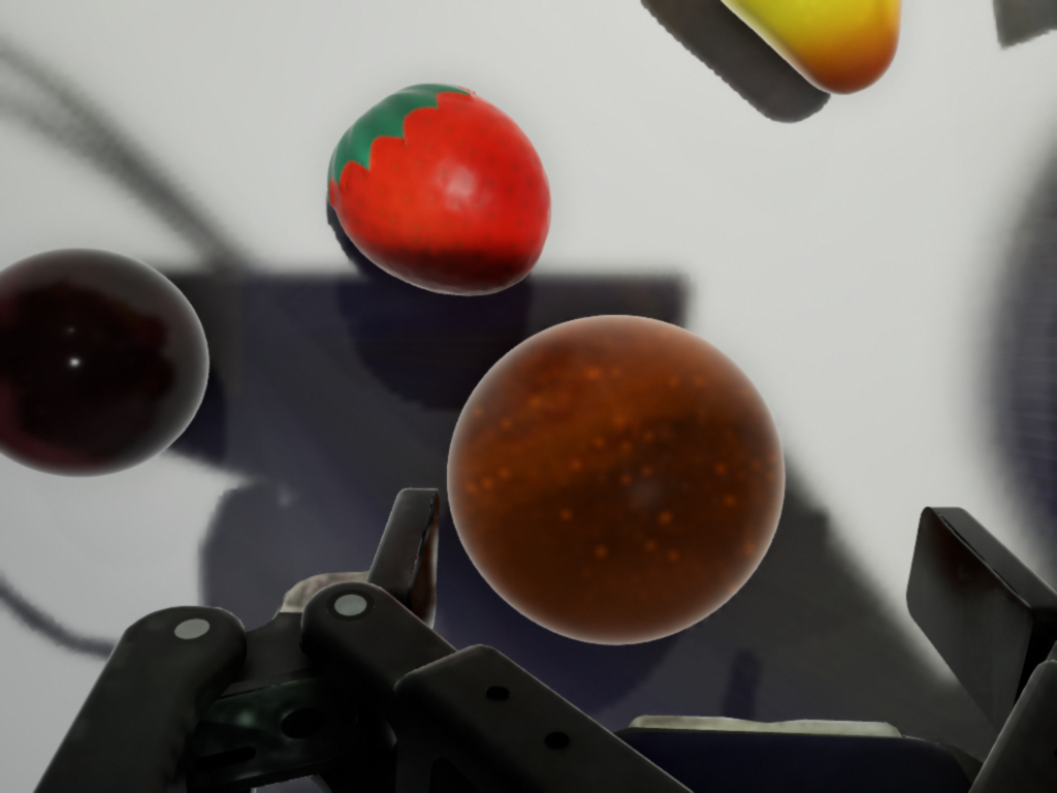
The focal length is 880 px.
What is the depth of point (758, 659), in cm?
24.8
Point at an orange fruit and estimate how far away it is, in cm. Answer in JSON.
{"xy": [661, 505], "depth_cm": 15.7}
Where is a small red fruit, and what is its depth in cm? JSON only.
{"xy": [446, 154], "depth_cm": 16.4}
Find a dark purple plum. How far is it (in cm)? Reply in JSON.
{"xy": [79, 372], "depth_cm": 17.4}
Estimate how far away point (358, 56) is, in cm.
19.8
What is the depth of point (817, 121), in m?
0.199
